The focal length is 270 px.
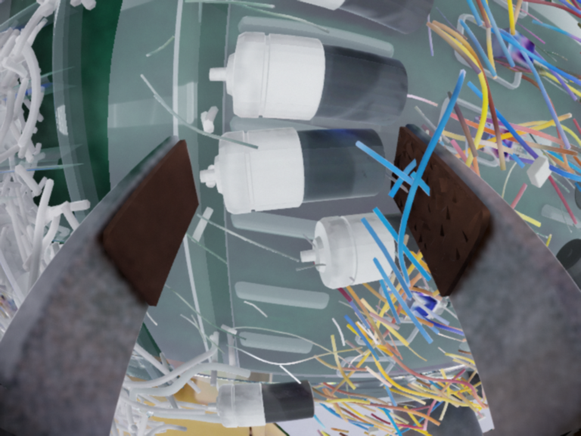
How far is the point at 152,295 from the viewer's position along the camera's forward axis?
0.056 m

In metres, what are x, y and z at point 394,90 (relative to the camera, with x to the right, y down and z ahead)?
(0.031, -0.038, 0.069)

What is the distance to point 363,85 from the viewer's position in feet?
0.220

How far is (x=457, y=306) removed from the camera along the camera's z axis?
5.1cm

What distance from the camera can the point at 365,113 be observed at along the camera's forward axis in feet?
0.245

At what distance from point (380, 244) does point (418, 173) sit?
1.05 inches

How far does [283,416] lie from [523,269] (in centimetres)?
13.7

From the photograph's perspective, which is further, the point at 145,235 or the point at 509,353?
the point at 145,235

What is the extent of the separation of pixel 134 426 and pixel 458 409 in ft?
1.626

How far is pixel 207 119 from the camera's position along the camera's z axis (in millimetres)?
83

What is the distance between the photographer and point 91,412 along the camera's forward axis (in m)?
0.029

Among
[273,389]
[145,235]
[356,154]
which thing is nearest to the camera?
[145,235]

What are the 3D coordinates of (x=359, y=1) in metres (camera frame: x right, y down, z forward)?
(0.021, -0.066, 0.060)

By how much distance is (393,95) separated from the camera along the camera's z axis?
6.9 cm

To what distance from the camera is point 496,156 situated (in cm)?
7.5

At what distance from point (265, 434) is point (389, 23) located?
26.43 inches

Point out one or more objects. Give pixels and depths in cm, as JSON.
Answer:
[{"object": "white-capped cylinder", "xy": [296, 169], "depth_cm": 7.5}]

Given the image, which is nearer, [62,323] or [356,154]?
[62,323]
